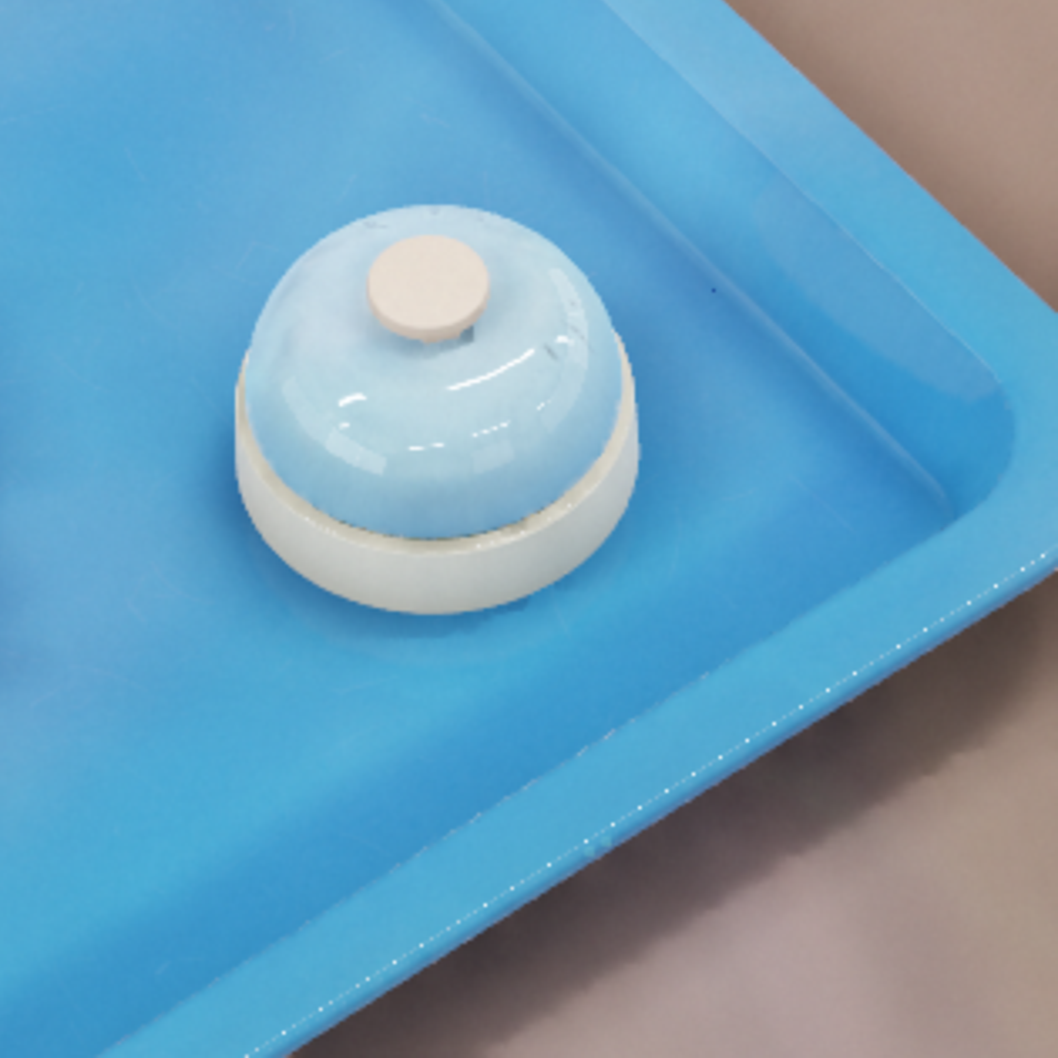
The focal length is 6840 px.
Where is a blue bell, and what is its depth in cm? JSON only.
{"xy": [421, 371], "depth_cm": 109.4}
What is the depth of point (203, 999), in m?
1.038
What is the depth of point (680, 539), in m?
1.118
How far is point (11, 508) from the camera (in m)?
1.134
